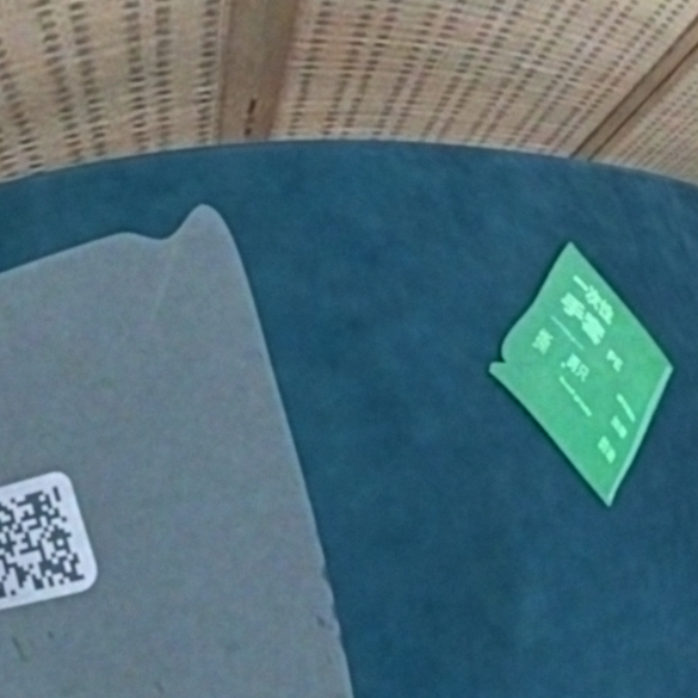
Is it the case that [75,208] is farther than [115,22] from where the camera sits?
No

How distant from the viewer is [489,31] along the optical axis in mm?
478

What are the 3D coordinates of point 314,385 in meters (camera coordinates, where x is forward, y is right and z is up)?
(0.207, -0.013, -0.014)

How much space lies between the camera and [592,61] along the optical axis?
533mm

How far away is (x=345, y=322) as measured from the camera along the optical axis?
0.724 feet

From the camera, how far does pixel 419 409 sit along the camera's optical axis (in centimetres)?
21.7

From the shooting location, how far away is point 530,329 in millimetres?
247

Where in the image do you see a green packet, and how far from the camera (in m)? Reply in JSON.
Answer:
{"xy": [595, 424], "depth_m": 0.240}

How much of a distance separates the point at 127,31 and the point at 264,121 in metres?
0.182

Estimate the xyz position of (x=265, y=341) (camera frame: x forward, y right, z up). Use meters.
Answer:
(0.207, -0.031, 0.003)

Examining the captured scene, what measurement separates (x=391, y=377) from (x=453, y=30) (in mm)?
414

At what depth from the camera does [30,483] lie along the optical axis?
155mm

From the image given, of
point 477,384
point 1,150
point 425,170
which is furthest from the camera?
point 1,150

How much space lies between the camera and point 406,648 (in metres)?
0.182

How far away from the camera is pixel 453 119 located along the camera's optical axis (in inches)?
23.72

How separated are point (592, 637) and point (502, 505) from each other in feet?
0.250

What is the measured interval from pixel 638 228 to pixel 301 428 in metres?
0.251

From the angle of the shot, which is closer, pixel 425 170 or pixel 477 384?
pixel 477 384
